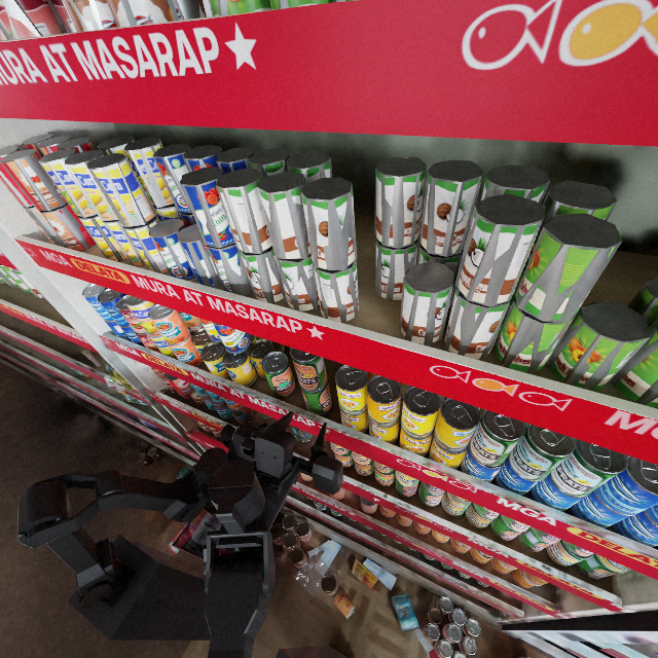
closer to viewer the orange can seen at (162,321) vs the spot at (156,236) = The spot at (156,236)
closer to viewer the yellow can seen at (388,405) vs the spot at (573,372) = The spot at (573,372)
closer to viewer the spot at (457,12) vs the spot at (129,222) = The spot at (457,12)
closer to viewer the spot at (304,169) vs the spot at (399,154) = The spot at (304,169)
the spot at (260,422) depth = 96.9 centimetres
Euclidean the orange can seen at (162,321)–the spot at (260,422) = 43.8 centimetres
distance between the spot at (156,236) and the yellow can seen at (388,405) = 41.8 centimetres
